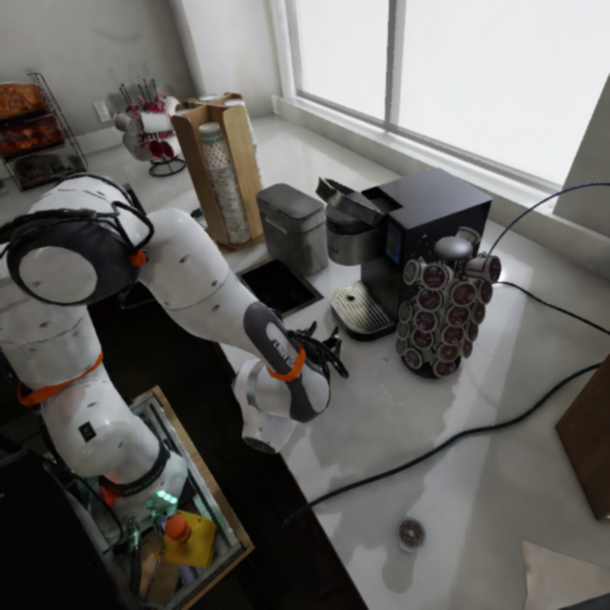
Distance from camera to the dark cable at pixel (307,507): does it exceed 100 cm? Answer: No.
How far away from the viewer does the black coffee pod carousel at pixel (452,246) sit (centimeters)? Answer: 68.4
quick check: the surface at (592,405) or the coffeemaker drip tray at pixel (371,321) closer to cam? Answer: surface at (592,405)
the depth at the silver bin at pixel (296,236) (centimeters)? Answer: 109.0
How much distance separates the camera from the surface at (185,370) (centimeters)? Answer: 207.5
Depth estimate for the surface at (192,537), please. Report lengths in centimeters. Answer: 73.4
